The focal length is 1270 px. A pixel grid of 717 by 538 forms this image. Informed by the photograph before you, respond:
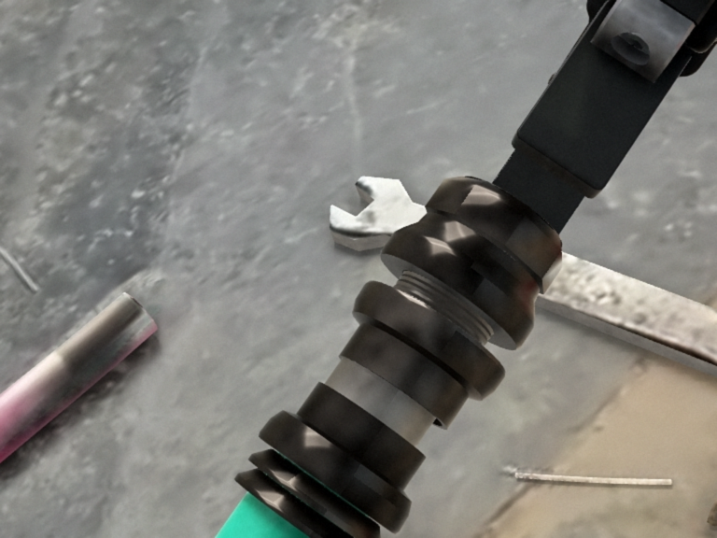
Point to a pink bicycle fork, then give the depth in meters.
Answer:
[21, 419], 0.563 meters

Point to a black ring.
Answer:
(322, 502)

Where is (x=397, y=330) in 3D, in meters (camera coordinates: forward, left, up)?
(0.277, -0.008, -0.013)

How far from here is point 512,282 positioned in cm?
28.0

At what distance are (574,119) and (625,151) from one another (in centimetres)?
1.3

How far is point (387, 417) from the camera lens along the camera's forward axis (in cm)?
27.8

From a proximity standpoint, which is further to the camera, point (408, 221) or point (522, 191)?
point (408, 221)

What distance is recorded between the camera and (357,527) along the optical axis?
27.3 cm

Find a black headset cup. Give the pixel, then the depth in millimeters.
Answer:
[330, 450], 272 millimeters

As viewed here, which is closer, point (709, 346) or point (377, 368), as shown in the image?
point (377, 368)

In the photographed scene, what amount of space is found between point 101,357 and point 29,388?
34mm

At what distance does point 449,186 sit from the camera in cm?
29.2

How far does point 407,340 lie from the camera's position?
0.277 m

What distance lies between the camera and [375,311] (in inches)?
11.08

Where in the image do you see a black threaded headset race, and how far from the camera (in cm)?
[500, 279], 27.8 cm

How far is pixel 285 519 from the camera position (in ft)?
0.897

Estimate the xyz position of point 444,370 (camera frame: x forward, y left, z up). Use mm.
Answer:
(279, -19, -22)

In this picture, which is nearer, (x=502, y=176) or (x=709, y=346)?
(x=502, y=176)

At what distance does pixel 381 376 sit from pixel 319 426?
0.68 inches

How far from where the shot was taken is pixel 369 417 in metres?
0.276
